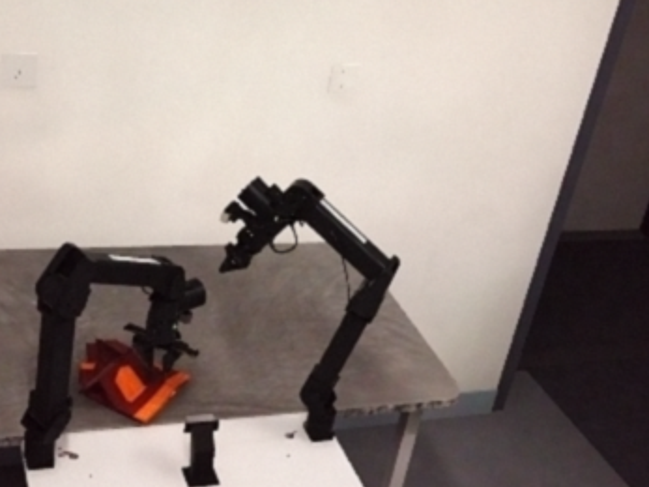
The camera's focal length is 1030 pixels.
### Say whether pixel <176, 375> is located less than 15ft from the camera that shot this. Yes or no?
Yes.

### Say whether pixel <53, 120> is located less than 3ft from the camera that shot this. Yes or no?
No.

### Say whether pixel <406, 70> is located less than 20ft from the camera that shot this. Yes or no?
Yes.

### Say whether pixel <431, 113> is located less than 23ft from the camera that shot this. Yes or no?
Yes.

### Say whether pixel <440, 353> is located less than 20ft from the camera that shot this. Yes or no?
Yes.

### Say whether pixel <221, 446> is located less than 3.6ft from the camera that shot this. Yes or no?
No.

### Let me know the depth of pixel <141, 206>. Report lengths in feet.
9.3

